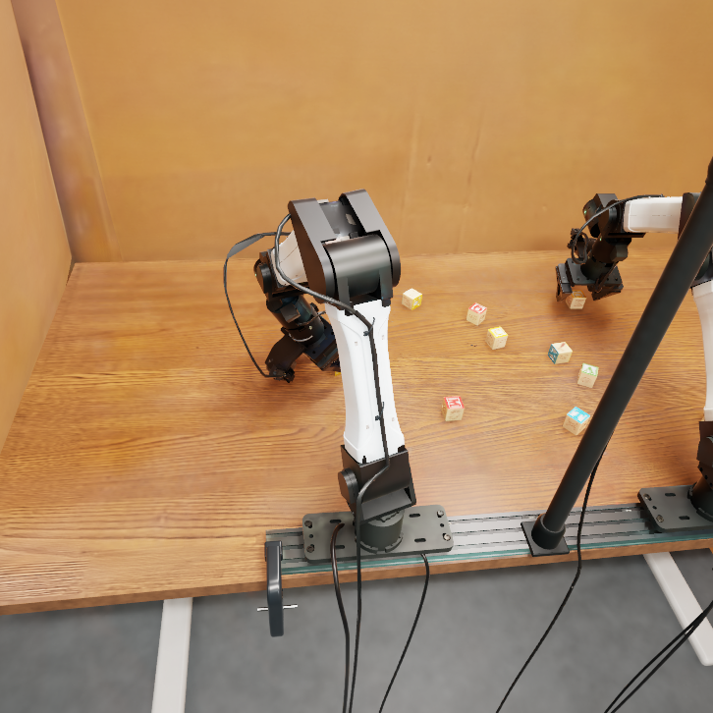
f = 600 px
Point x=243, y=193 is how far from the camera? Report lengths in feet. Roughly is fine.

Point x=243, y=193 lies at roughly 4 ft from the camera.

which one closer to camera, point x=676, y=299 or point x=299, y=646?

Of point x=676, y=299 and point x=299, y=646, the one in front from the camera's view is point x=676, y=299.

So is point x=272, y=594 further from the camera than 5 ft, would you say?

No.

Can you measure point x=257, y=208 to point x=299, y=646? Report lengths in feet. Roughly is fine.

The vector from point x=257, y=208 to point x=299, y=646 has a length of 3 ft.

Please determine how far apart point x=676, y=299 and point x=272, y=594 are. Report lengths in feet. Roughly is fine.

The direct distance between point x=676, y=299 and point x=272, y=594 works out to 2 ft.

